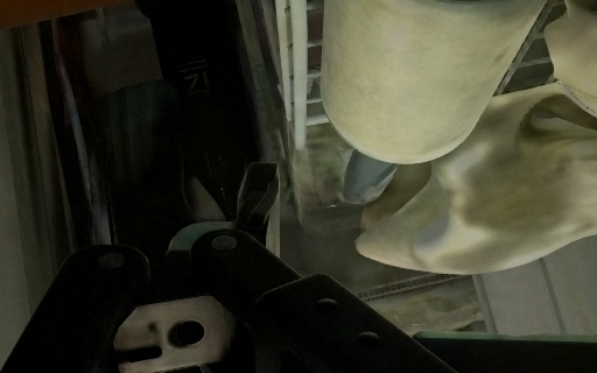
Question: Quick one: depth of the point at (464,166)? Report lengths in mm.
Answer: 296

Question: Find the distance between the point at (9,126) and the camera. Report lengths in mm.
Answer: 1339

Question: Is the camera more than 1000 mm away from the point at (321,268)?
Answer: Yes.

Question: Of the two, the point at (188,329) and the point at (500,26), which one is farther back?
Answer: point at (500,26)

